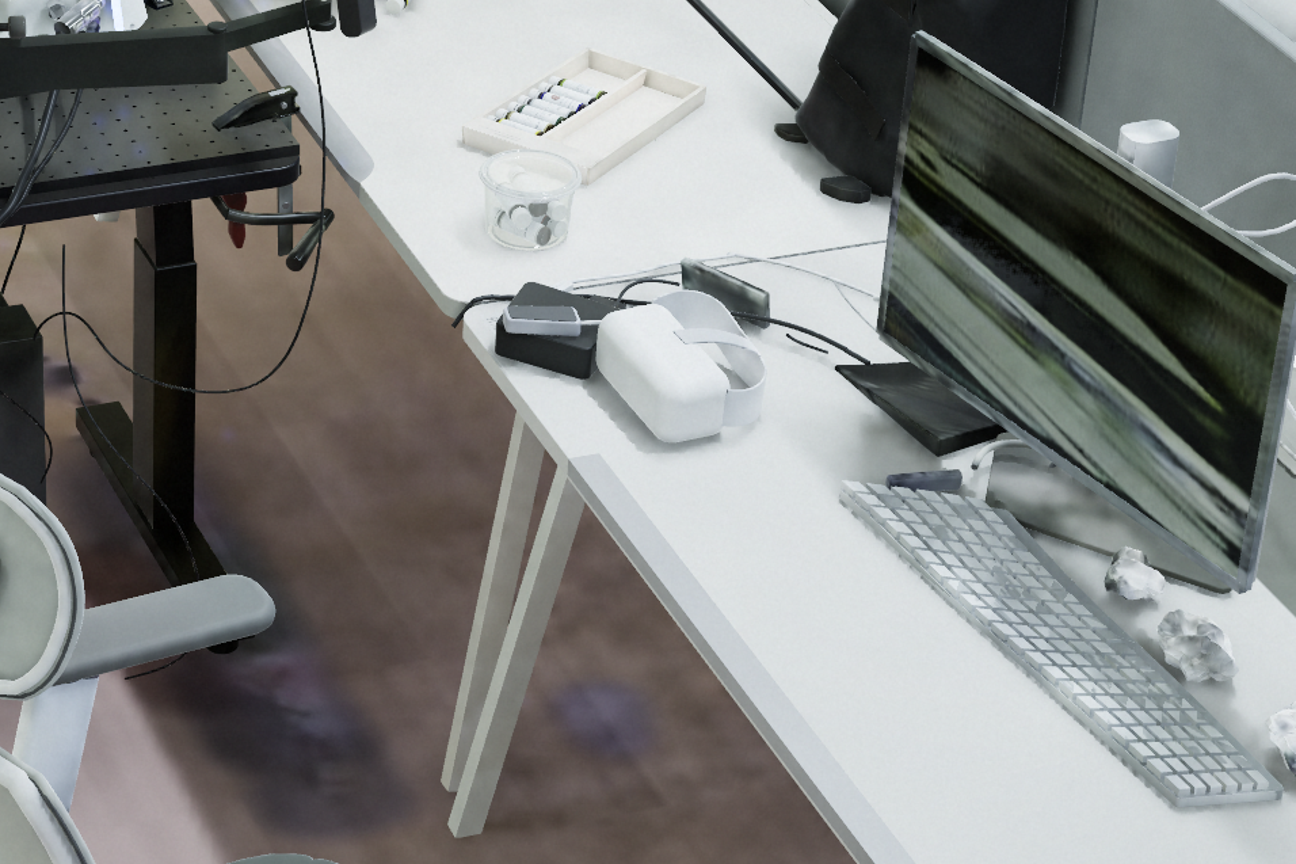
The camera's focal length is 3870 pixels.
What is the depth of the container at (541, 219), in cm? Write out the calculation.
Actual size ≈ 9.8 cm
Edge pixels: (485, 216), (569, 222)
Size in the image = √((569 − 485)² + (222 − 216)²) = 84 px
Depth = focal length × actual size ÷ size in the image = 3870 × 9.8 ÷ 84 = 451.5 cm
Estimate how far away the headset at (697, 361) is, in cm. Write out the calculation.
Actual size ≈ 16.2 cm
Edge pixels: (616, 390), (752, 342)
Size in the image = √((752 − 616)² + (390 − 342)²) = 144 px
Depth = focal length × actual size ÷ size in the image = 3870 × 16.2 ÷ 144 = 435.4 cm
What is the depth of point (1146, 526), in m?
3.861
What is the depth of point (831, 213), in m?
4.635
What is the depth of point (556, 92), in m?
4.835
